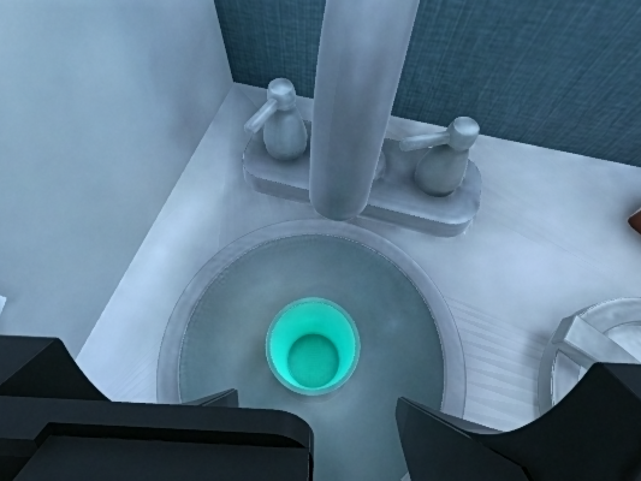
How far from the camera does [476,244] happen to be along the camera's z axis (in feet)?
0.673

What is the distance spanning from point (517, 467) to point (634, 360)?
0.141m

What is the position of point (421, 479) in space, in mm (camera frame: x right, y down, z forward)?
(35, 84, 115)

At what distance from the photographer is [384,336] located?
0.223 metres

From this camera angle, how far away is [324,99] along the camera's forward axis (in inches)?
2.81

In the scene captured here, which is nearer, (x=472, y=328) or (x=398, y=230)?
(x=472, y=328)

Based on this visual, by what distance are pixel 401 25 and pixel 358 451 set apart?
0.204m

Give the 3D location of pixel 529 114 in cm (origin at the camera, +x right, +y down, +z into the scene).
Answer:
(14.2, -8.5, 22.4)

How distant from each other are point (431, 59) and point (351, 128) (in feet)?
0.573

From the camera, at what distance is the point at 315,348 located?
0.229 m

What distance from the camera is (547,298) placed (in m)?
0.191

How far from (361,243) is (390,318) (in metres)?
0.057

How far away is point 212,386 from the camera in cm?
19.1

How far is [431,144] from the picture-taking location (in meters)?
0.171

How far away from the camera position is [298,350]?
8.99 inches

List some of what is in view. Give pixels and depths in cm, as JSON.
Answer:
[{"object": "spout", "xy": [369, 47], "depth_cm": 6.2}, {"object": "green cup", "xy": [309, 336], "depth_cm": 23.3}, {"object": "tap handle", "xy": [429, 177], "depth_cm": 19.2}]

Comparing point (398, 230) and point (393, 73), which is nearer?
point (393, 73)

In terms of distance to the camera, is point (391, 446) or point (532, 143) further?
point (532, 143)
